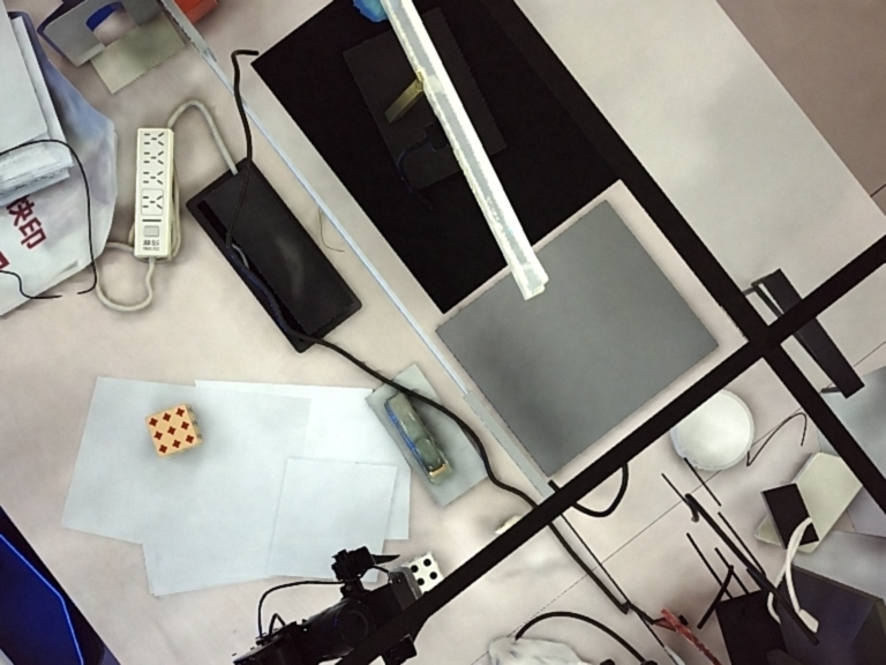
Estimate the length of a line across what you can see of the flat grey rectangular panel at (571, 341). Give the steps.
Actual size ~ 29.6 cm
Endpoints: (491, 404), (662, 272)
Size in the image = sqrt((662 - 491)**2 + (404 - 272)**2) = 216 px
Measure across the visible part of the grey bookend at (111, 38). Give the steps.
Actual size ~ 14.1 cm
Endpoints: (73, 63), (160, 7)
Size in the image = sqrt((160 - 73)**2 + (63 - 7)**2) = 103 px
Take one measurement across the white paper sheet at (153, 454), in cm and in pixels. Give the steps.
Actual size ~ 28.3 cm
Endpoints: (82, 439), (283, 484)
Size in the image = sqrt((283 - 82)**2 + (484 - 439)**2) = 206 px
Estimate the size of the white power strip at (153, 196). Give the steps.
Actual size ~ 18.3 cm
Endpoints: (152, 263), (155, 128)
Size in the image = sqrt((155 - 152)**2 + (263 - 128)**2) = 135 px
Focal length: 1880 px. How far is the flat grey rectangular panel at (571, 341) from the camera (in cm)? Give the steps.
Distance from the camera = focal length * actual size / size in the image = 1880 * 29.6 / 216 = 257.6 cm
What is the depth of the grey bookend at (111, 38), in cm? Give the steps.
Distance from the camera = focal length * actual size / size in the image = 1880 * 14.1 / 103 = 257.4 cm
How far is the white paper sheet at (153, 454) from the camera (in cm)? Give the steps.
Distance from the camera = focal length * actual size / size in the image = 1880 * 28.3 / 206 = 258.3 cm
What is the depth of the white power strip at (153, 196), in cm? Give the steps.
Distance from the camera = focal length * actual size / size in the image = 1880 * 18.3 / 135 = 254.8 cm
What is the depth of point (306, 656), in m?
2.346
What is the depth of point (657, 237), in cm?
259.4
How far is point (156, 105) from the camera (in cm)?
260.2
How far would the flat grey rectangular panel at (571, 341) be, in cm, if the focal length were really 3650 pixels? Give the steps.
Distance from the camera = focal length * actual size / size in the image = 3650 * 29.6 / 216 = 500.2 cm
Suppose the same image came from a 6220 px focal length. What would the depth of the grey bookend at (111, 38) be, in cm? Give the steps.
Distance from the camera = focal length * actual size / size in the image = 6220 * 14.1 / 103 = 851.5 cm
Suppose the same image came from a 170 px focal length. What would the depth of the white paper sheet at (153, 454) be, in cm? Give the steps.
Distance from the camera = focal length * actual size / size in the image = 170 * 28.3 / 206 = 23.4 cm
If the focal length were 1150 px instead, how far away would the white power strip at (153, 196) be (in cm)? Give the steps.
Distance from the camera = focal length * actual size / size in the image = 1150 * 18.3 / 135 = 155.9 cm
